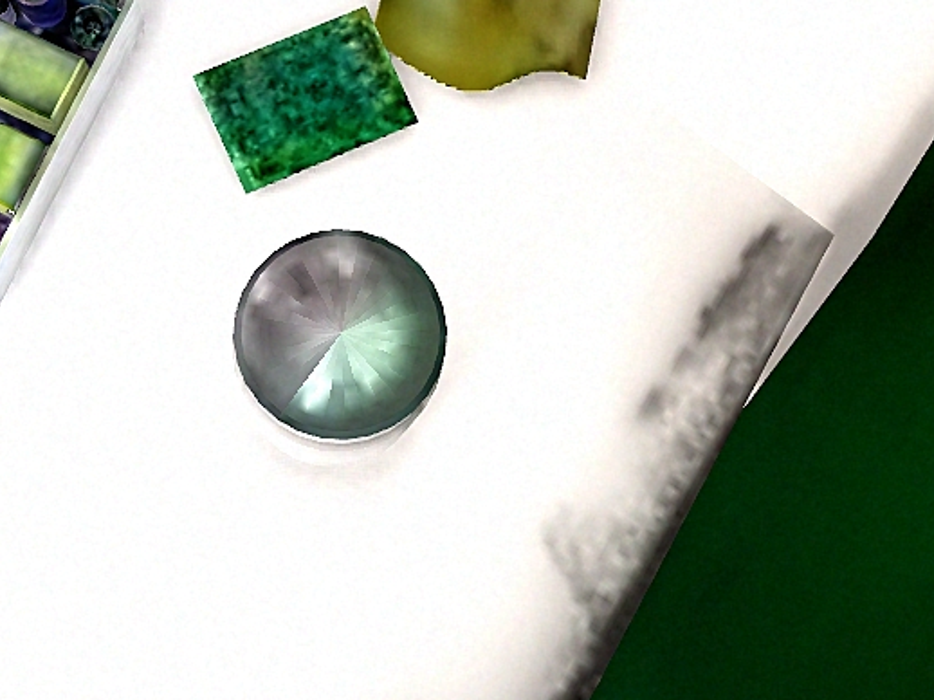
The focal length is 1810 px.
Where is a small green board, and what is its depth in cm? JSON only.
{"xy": [338, 69], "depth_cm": 57.0}
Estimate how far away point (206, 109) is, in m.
0.568
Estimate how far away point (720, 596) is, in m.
0.585
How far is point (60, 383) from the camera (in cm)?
55.3
